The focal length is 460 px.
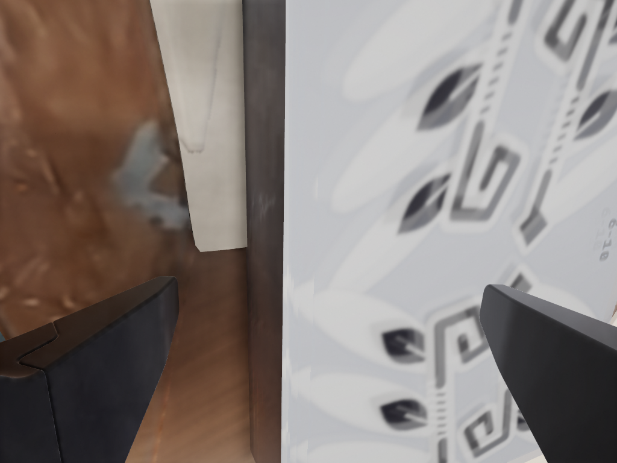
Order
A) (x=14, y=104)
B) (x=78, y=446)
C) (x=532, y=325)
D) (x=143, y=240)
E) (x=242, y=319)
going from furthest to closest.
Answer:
1. (x=242, y=319)
2. (x=143, y=240)
3. (x=14, y=104)
4. (x=532, y=325)
5. (x=78, y=446)

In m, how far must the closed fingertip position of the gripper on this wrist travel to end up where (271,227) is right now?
0.03

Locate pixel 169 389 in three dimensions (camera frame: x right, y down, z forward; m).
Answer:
(-0.050, 0.057, 0.164)

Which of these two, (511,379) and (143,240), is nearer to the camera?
(511,379)

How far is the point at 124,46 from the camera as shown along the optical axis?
12.3 cm

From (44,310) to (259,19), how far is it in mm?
105

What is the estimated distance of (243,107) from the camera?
139 millimetres

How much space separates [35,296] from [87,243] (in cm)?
2.1

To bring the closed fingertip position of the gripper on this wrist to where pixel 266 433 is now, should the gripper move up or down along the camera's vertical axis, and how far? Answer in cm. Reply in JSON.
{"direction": "down", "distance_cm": 5.4}

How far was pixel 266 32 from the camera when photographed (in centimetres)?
11.5

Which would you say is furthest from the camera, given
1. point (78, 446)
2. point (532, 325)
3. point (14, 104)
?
point (14, 104)

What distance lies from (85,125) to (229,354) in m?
0.09

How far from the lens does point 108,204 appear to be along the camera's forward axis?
134 millimetres

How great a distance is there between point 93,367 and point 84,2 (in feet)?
0.31

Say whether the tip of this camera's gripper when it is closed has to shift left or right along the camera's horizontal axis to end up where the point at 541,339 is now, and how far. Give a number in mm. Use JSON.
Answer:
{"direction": "right", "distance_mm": 40}

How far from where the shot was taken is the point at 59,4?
114mm

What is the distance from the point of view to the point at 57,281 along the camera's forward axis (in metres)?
0.14

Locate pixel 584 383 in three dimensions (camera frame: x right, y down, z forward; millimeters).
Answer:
(48, 27, 80)

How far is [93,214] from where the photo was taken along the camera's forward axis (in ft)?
0.44

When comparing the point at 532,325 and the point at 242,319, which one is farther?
the point at 242,319

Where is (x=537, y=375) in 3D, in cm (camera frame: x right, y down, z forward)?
(4.6, 2.9, 9.2)

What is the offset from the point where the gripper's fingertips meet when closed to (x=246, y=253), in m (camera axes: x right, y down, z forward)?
(-0.027, -0.010, 0.043)

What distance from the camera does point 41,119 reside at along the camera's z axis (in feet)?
0.40

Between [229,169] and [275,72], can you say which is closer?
[275,72]

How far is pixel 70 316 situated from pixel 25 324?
7.1 centimetres

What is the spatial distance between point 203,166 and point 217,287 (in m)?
0.04

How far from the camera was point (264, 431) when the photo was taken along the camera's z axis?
0.541 ft
